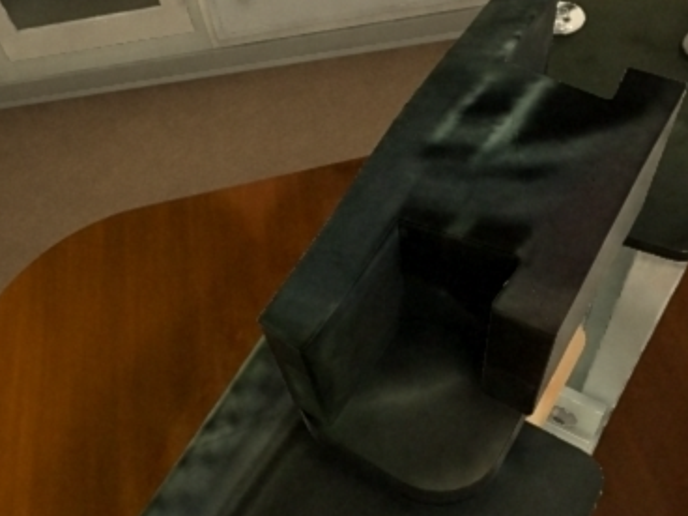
Looking at this photo, what's the depth of the spot at pixel x=552, y=243 in inches? Digits only. Answer: 4.8
What's the 3D distance the spot at pixel x=290, y=380 to the spot at pixel x=589, y=315 in inches? Digits only. Answer: 8.5
For this image, determine the depth of the spot at pixel x=290, y=380. [inches] Digits only. Answer: 5.3
Quick one: depth of the spot at pixel x=348, y=128 in inches? Digits only. Answer: 64.6
